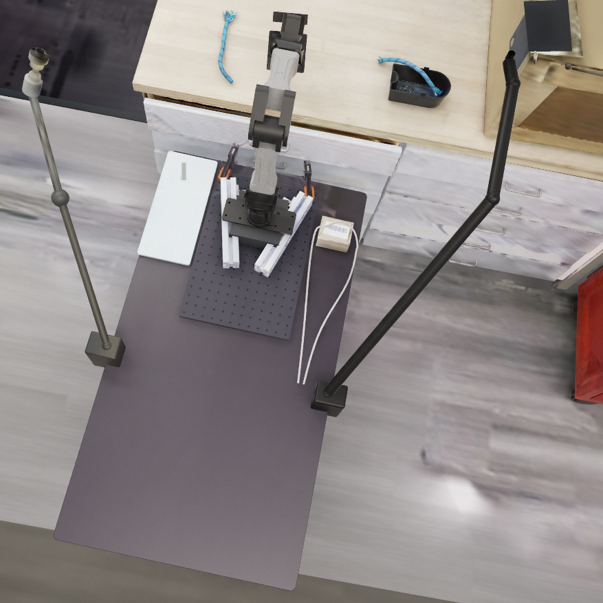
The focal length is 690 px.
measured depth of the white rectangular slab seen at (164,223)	1.93 metres
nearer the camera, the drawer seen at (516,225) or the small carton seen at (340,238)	The small carton
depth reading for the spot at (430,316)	2.70 metres
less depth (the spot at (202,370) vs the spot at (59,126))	The spot at (202,370)
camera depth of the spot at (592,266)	2.58 metres
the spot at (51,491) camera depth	2.35 metres
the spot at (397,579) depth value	2.37 metres
